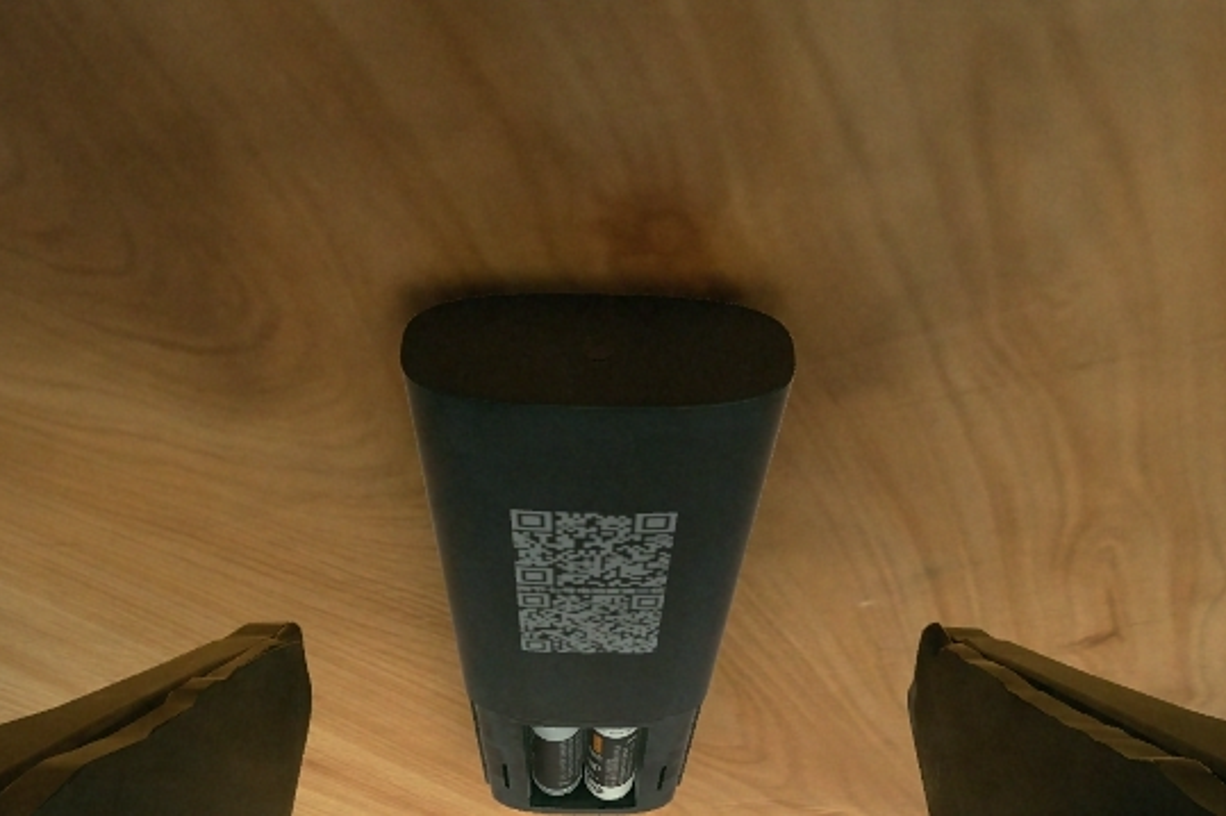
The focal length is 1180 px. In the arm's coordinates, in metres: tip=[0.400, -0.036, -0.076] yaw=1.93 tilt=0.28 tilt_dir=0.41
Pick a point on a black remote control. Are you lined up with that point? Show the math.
Black remote control: at (547, 544)
Going straight down, the gripper lands at: (612, 470)
Error right in the image ≈ -0.007 m
Error up in the image ≈ -0.016 m
Image right, in the arm's axes = (cos(yaw), sin(yaw)) = (cos(1.93), sin(1.93)) = (-0.352, 0.936)
Image up, in the arm's axes = (-sin(yaw), cos(yaw)) = (-0.936, -0.352)
Move = error right * image right + error up * image up = -0.007 * (-0.352, 0.936) + (-0.016) * (-0.936, -0.352) = (0.017, -0.001) m
New position = tip + move = (0.400, -0.036) + (0.017, -0.001) = (0.417, -0.037) m
Length of the move = sqrt(0.017^2 + (-0.001)^2) = 0.017 m
Lined up (within 0.02 m)? 0.017 < 0.02, so yes
